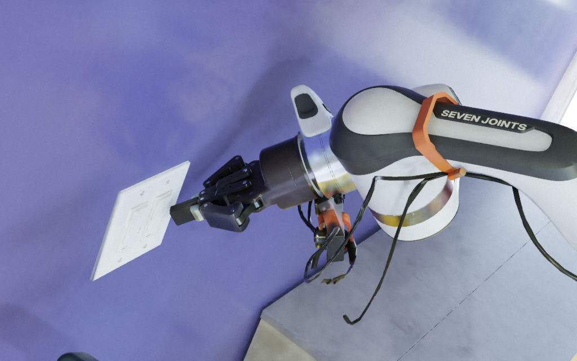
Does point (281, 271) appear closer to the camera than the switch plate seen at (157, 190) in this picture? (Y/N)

N

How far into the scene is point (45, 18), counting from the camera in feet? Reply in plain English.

It's roughly 2.9 feet from the lens.

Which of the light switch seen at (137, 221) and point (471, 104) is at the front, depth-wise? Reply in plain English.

The light switch seen at (137, 221) is closer.

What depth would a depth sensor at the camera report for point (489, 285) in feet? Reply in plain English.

7.0 feet, roughly.

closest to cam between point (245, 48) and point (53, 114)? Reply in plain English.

That's point (53, 114).

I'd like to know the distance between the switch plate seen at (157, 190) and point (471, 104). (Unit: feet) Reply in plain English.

Approximately 4.0 feet.

